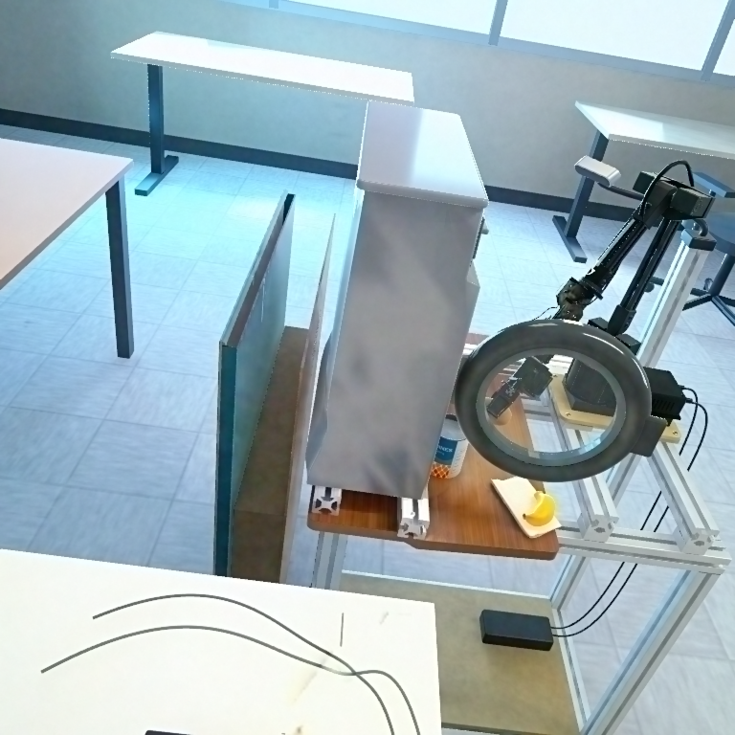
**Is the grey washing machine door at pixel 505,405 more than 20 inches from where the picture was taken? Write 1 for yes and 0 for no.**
1

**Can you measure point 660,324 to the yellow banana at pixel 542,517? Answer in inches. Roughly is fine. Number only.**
20

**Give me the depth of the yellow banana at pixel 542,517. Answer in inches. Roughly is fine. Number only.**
39

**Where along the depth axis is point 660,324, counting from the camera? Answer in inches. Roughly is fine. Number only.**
50

